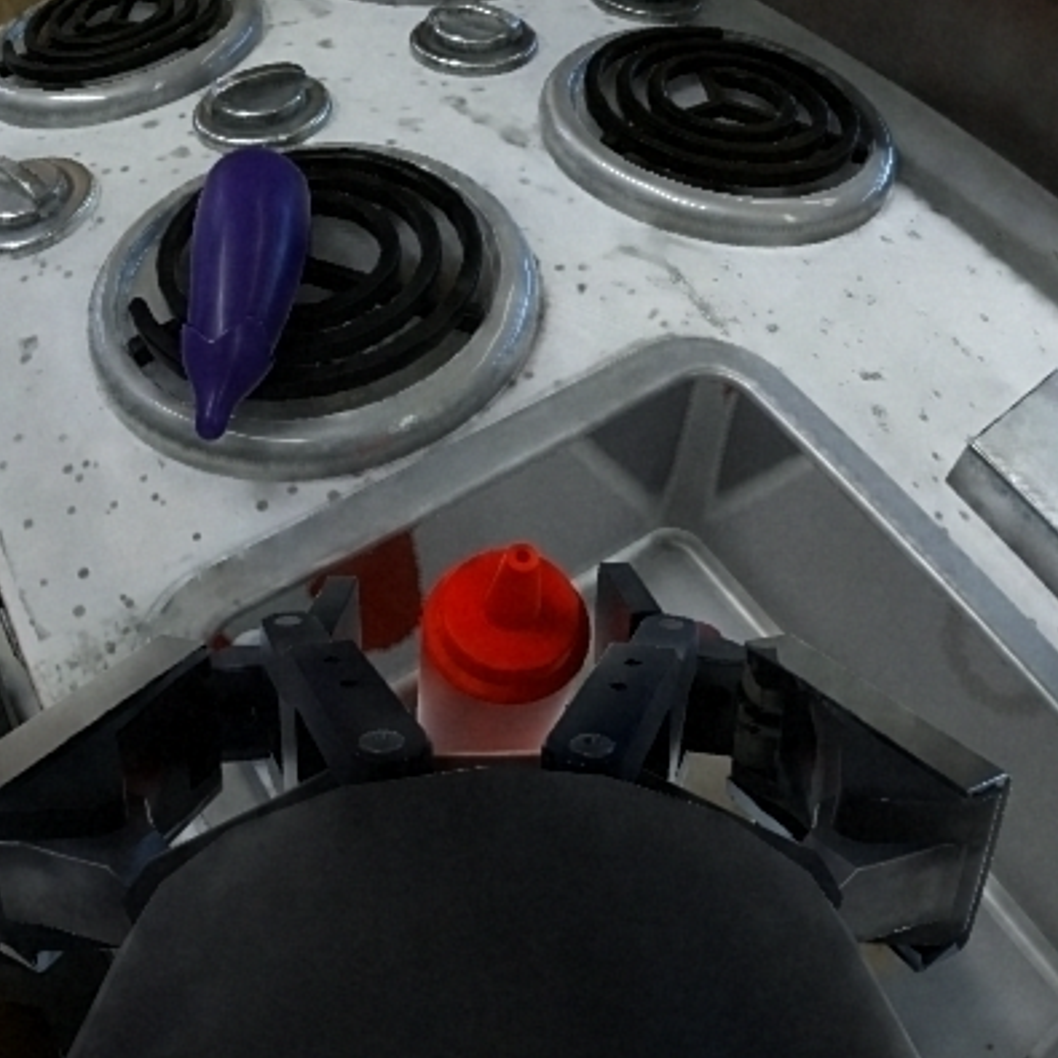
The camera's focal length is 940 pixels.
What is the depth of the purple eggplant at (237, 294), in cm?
23.3
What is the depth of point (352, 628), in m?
0.186
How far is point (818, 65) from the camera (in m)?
0.341
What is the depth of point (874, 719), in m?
0.121
